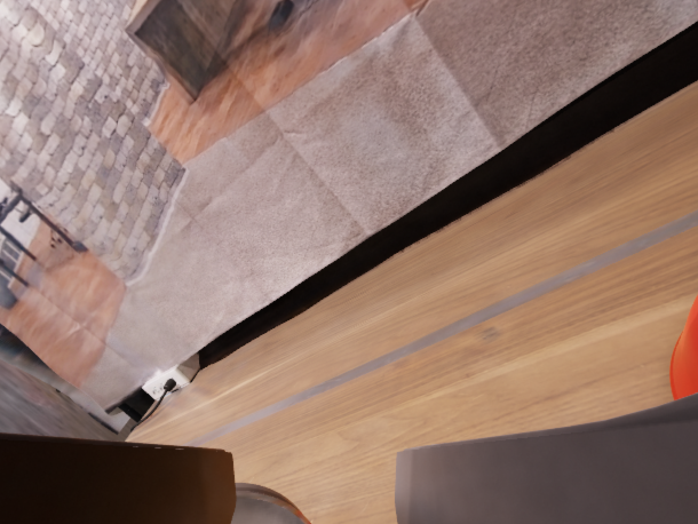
Give me the depth of the spot at x=553, y=164.
That's 0.561 meters.
How much farther from the camera is the spot at x=121, y=145 than the spot at x=583, y=156?
0.108 meters more distance.
Camera distance of the spot at x=31, y=199?
Looks like 0.727 meters.
Order the spot at x=89, y=238 and the spot at x=153, y=386 by distance to the camera: which is closest?
The spot at x=89, y=238 sits closer.
If you measured straight from the spot at x=583, y=156 to the spot at x=89, y=238 with a ruler, what would you get?
Close to 0.811 meters.
